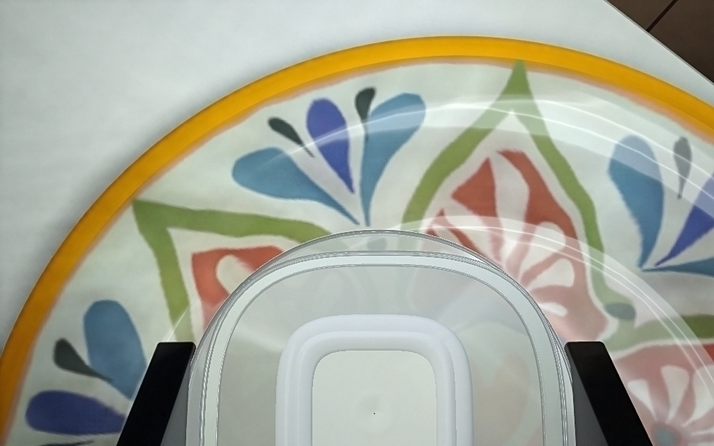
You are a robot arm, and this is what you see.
(1) Roughly how far is the surface at column 567, row 69 from the surface at column 699, row 104 in the actual scene? Report lengths in millimeters. Return JSON.
Solution: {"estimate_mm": 40}
(2) Which of these is closer to the viewer: the surface at column 70, row 397 or the surface at column 697, row 7? Return JSON.
Solution: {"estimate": "surface at column 70, row 397"}
(3) How far away from the viewer does the surface at column 692, row 51 sit? Report lengths in millimeters. Return JSON.
Solution: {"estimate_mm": 1247}
(4) Checking: how far is the surface at column 648, row 440 from the surface at column 5, row 434? Report lengths in millimeters. Return JSON.
Solution: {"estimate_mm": 160}
(5) Pick the farther one: the surface at column 648, row 440 or the surface at column 5, row 434. Return JSON.
Solution: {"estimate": "surface at column 5, row 434"}
(6) what is distance between the surface at column 70, row 397 and the surface at column 697, row 7
Report lengths in millimeters. Return JSON.
Solution: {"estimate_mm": 1293}
(7) What's the depth of the surface at column 699, row 104 in this frame? Report lengths in millimeters. Return JSON.
Solution: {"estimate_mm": 229}
(8) depth of the surface at column 567, row 69
Report lengths in millimeters. Return JSON.
Solution: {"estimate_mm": 231}
